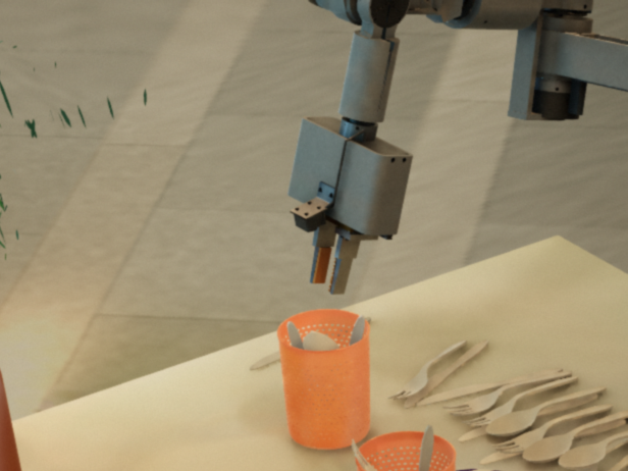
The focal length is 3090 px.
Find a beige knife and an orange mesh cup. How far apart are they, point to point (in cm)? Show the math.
Beige knife: at (463, 359), depth ≈ 311.2 cm
Orange mesh cup: at (300, 427), depth ≈ 296.7 cm
Gap in the image plane ≈ 17.8 cm
Depth gap = 311.2 − 296.7 = 14.5 cm
Total distance = √(gap in the image plane² + depth gap²) = √(17.8² + 14.5²) = 23.0 cm
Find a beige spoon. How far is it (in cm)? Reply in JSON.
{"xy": [518, 420], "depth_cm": 298.8}
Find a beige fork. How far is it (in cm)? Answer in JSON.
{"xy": [536, 434], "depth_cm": 295.6}
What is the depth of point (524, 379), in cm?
304.9
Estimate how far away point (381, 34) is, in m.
3.07
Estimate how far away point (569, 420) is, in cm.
297.1
